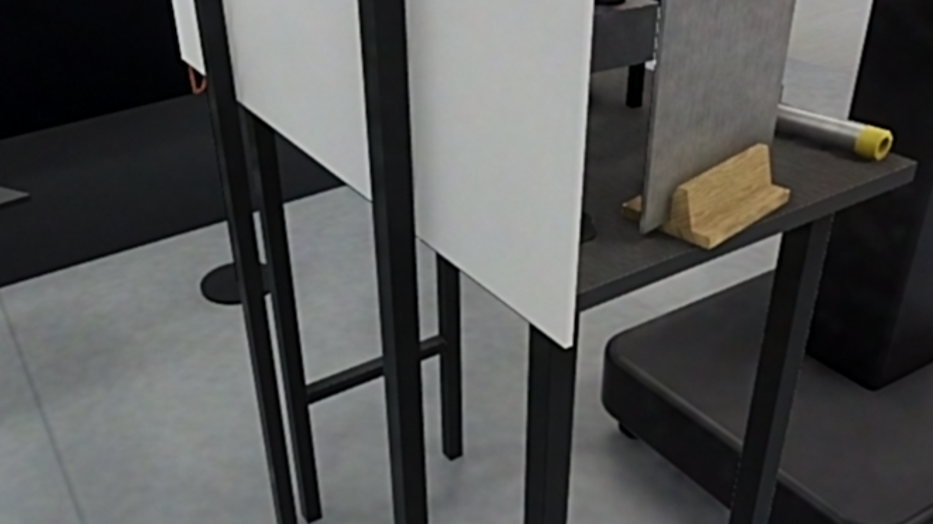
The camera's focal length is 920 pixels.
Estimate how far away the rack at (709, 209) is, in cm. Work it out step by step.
Physical size ≈ 5.2 cm
Edge pixels: (703, 173), (737, 230)
Size in pixels = √((737 - 703)² + (230 - 173)²) = 66 px
Depth = focal length × physical size / size in pixels = 920 × 5.2 / 66 = 72.5 cm
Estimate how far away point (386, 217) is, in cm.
73.8
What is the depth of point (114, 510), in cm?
169.9
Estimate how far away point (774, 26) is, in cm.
71.3
